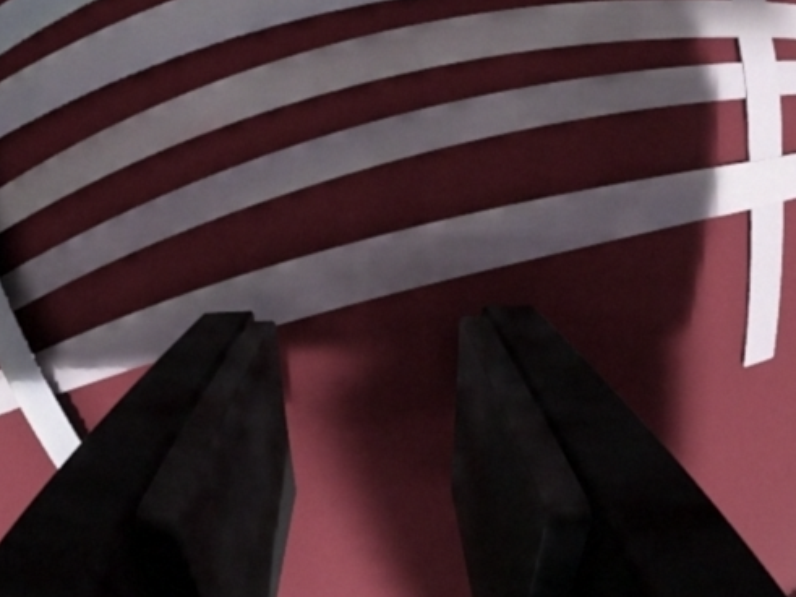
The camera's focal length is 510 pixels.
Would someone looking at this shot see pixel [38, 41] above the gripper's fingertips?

yes

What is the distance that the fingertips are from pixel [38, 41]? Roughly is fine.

roughly 8 cm

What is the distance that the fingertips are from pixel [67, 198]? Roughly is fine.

roughly 6 cm

